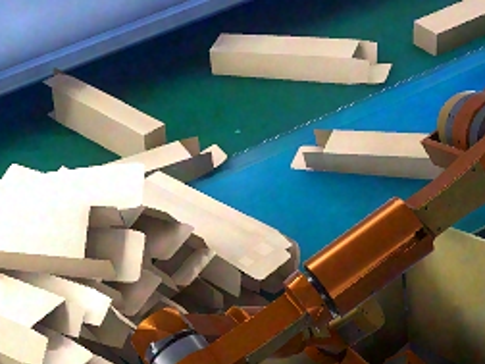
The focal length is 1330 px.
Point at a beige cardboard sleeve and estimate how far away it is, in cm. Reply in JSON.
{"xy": [81, 114], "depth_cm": 224.2}
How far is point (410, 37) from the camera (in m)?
2.44
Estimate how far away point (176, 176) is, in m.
2.10
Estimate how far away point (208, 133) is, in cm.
224.0
